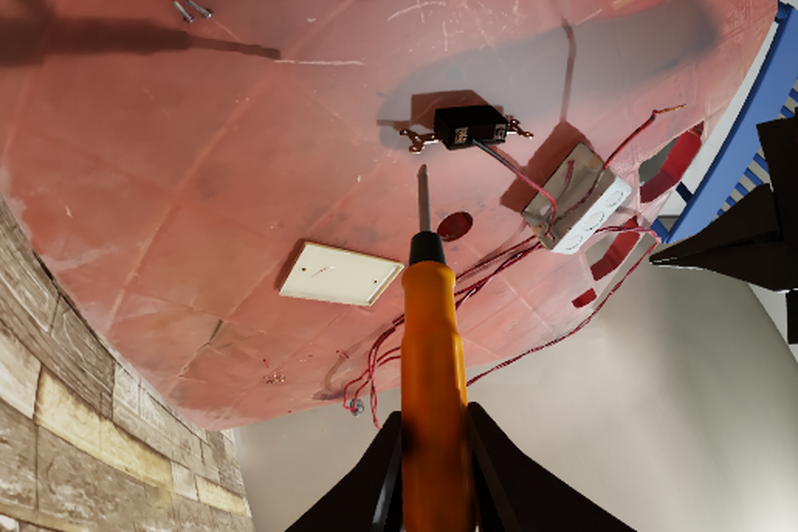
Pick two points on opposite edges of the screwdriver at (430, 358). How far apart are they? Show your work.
True size: about 2.0 cm
Edge pixels: (399, 360), (462, 358)
Size in the image = sqrt((462 - 399)^2 + (360 - 358)^2) = 63 px
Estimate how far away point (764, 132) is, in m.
0.092
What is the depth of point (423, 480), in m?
0.089
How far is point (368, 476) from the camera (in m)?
0.070
